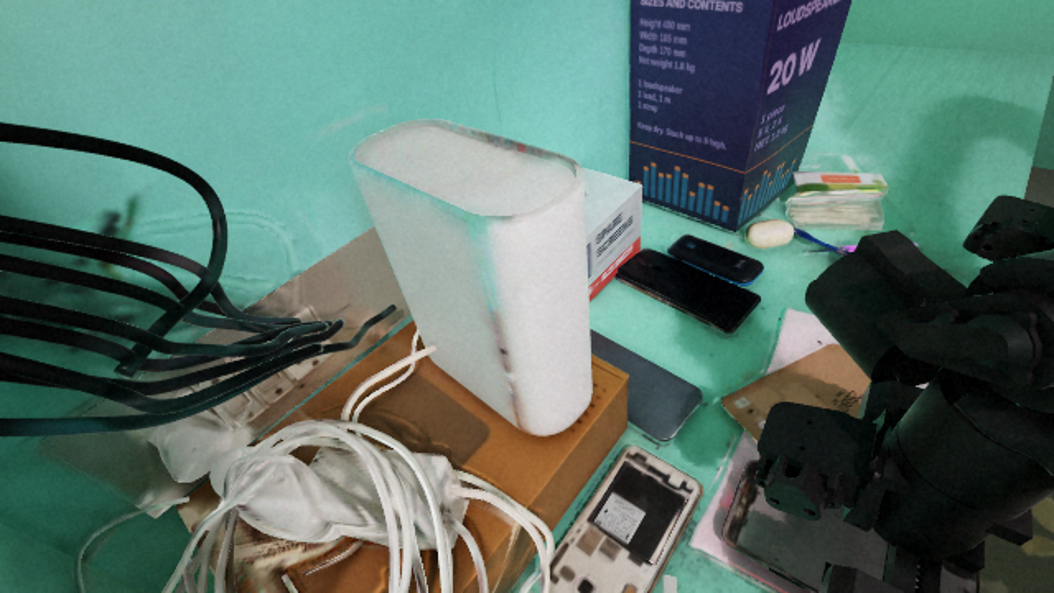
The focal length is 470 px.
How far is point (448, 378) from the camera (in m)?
0.425
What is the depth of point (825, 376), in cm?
46.6
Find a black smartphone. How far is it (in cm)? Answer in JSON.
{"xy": [692, 284], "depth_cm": 57.6}
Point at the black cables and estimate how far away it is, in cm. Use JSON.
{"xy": [78, 241], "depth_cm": 18.3}
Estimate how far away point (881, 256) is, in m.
0.247
